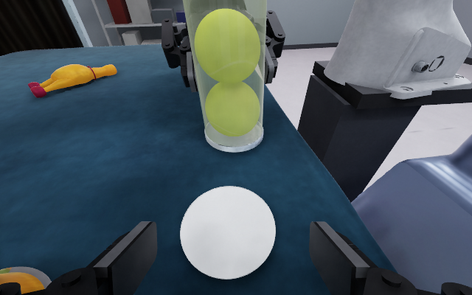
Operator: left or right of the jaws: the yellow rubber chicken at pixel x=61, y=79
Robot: left
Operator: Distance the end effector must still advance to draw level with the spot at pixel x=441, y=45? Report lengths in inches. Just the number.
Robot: 6.7
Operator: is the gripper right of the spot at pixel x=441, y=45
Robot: No
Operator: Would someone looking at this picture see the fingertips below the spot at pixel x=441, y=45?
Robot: Yes
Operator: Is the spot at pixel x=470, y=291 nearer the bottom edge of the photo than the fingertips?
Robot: Yes
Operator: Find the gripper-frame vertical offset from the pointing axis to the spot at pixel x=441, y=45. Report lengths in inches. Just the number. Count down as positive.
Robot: -7.1
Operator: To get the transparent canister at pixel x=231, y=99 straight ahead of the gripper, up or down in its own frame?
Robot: up
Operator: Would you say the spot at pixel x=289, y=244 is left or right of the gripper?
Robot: right
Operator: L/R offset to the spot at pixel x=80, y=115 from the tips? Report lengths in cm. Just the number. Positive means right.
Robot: -23.0
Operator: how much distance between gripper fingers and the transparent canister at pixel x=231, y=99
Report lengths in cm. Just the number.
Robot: 11.6
